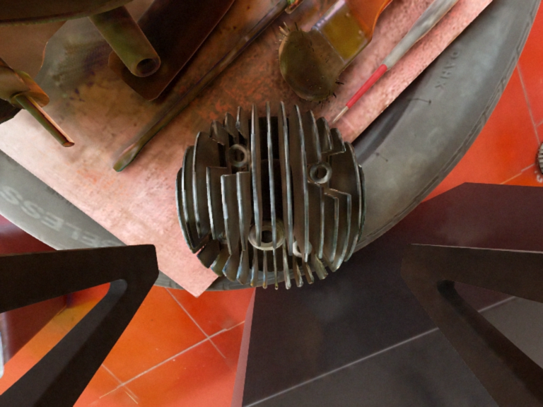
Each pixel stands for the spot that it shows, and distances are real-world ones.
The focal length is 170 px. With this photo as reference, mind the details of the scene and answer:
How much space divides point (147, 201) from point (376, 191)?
0.213 m

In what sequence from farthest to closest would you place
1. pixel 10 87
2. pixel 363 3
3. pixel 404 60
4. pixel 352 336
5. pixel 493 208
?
pixel 493 208 → pixel 352 336 → pixel 404 60 → pixel 363 3 → pixel 10 87

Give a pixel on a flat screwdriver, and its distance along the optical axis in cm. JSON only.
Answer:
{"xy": [137, 148], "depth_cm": 13.9}

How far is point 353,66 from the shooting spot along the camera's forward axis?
0.433 ft

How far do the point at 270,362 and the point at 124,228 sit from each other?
0.224 meters

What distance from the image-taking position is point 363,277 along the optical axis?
0.831 ft

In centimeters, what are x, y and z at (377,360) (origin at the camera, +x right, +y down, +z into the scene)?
(10.4, 15.5, 16.6)

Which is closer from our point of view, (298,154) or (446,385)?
(298,154)

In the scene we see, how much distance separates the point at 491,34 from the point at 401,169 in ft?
0.402

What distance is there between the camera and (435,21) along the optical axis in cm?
11.8

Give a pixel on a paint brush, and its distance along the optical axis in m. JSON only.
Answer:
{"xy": [310, 71], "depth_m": 0.105}

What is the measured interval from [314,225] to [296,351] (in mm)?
195

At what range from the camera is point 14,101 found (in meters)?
0.088

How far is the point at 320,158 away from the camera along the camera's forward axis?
0.087m

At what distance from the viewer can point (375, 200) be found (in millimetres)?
163

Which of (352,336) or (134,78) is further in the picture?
(352,336)

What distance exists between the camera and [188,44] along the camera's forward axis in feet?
0.388

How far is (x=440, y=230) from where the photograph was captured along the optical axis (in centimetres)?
26.3

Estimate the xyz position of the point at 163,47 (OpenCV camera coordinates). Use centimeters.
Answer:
(-7.3, -10.5, 11.4)
